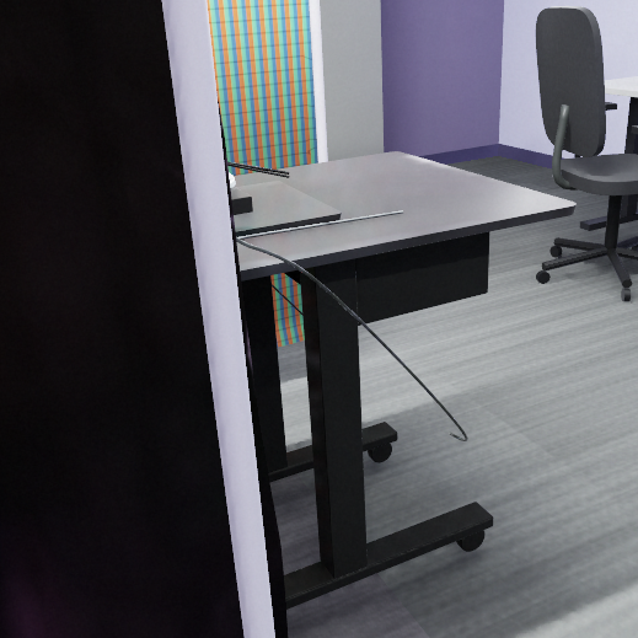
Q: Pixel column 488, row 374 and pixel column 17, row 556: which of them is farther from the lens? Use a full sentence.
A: Seen from the camera, of pixel column 488, row 374 and pixel column 17, row 556 the further one is pixel column 488, row 374.
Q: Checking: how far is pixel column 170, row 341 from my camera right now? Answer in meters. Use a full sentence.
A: Along the camera's viewing axis, pixel column 170, row 341 is 0.73 metres out.
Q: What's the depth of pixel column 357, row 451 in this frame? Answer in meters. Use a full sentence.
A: In this image, the depth of pixel column 357, row 451 is roughly 1.46 metres.
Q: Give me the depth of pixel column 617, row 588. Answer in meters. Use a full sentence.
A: Relative to the camera, pixel column 617, row 588 sits at a depth of 1.62 metres.
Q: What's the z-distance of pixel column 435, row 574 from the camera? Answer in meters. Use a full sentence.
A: From the lens, pixel column 435, row 574 is about 1.69 metres away.
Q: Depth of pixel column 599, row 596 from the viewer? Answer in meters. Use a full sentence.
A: The camera sees pixel column 599, row 596 at a depth of 1.60 metres.
